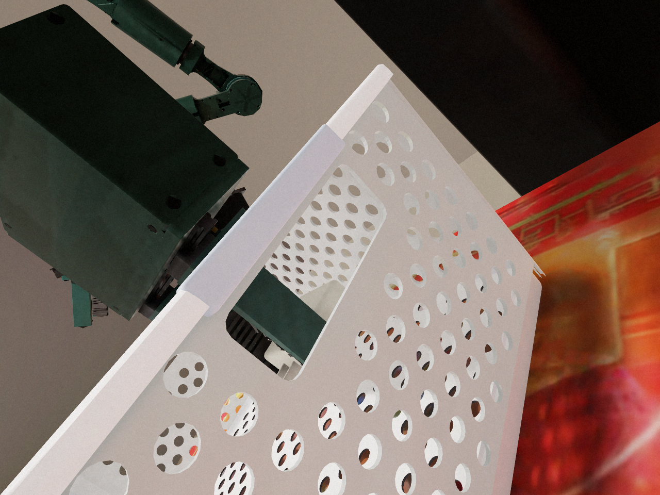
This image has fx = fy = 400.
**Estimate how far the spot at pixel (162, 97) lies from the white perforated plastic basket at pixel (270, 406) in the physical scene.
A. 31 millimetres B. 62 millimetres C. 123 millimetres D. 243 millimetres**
C

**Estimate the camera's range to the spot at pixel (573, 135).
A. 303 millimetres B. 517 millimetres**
A

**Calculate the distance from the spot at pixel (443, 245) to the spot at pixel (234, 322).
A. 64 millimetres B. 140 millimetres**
B

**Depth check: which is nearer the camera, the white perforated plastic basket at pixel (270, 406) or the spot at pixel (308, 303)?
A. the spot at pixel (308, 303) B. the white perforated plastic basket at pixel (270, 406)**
B

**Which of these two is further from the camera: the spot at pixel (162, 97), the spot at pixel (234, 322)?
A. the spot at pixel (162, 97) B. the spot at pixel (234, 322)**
B

